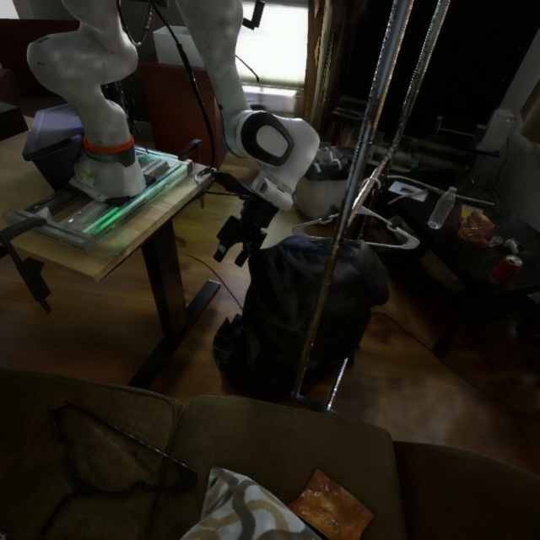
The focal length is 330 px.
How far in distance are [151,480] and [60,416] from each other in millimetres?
274

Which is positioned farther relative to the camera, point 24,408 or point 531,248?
point 531,248

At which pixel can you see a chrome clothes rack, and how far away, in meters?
(353, 180), 0.620 meters

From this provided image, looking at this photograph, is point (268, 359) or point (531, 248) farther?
point (531, 248)

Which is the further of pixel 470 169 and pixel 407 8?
pixel 470 169

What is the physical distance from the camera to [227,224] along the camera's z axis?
0.699 meters

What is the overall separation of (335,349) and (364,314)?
0.750ft

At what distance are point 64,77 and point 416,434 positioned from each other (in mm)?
1583

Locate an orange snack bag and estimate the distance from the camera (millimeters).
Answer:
(470, 227), 1447 millimeters

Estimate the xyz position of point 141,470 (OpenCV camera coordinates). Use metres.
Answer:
(-0.289, 0.451, 0.752)

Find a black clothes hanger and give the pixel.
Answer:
(185, 477)

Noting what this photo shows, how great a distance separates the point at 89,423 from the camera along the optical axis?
0.802 m

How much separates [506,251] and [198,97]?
142.0cm

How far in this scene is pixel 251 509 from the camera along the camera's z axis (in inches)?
23.81

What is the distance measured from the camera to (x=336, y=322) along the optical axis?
107.7cm

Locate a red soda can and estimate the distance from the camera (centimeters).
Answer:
(510,261), 121.4 centimeters

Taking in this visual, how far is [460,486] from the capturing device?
773 millimetres

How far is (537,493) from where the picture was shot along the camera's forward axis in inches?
30.63

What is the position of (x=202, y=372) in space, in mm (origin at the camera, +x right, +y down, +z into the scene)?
(-292, 441, 1437)

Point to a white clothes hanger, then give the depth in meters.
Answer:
(362,210), 1.020 meters

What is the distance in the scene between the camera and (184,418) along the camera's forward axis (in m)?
0.848

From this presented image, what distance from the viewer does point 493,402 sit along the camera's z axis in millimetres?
1431
